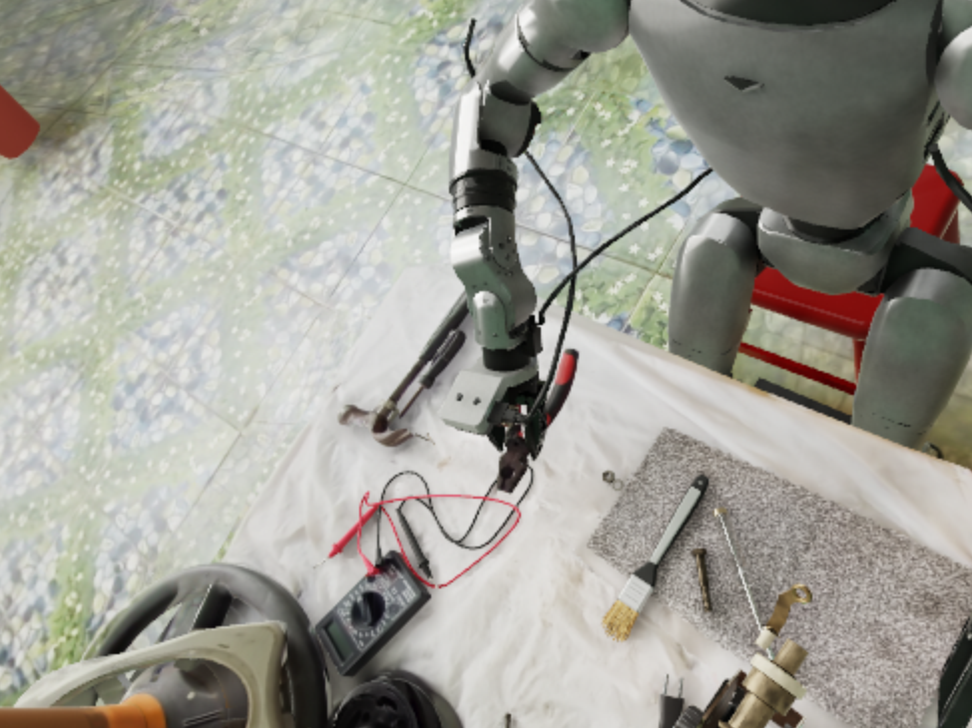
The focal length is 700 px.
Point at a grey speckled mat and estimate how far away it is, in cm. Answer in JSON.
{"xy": [785, 531], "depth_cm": 67.4}
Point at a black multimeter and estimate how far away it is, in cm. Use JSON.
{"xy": [354, 619], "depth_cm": 80.2}
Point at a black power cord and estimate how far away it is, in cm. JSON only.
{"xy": [669, 703], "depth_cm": 64.3}
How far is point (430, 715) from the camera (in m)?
0.741
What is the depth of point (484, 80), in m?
0.647
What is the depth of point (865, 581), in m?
0.630
